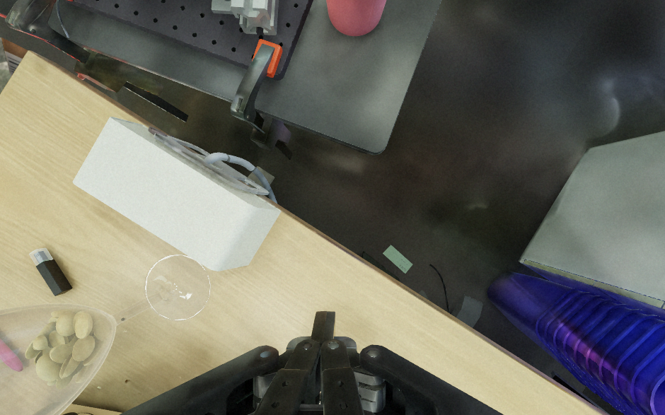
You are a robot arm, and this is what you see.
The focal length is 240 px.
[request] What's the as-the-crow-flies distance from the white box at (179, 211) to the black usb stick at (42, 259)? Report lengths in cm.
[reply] 20.4
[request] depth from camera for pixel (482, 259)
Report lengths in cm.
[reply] 100.9
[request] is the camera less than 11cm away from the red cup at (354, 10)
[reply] no
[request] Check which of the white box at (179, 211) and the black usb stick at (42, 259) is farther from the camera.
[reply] black usb stick
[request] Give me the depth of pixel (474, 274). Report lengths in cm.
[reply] 101.1
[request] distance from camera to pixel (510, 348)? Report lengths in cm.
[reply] 101.1
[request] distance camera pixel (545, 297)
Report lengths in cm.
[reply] 74.9
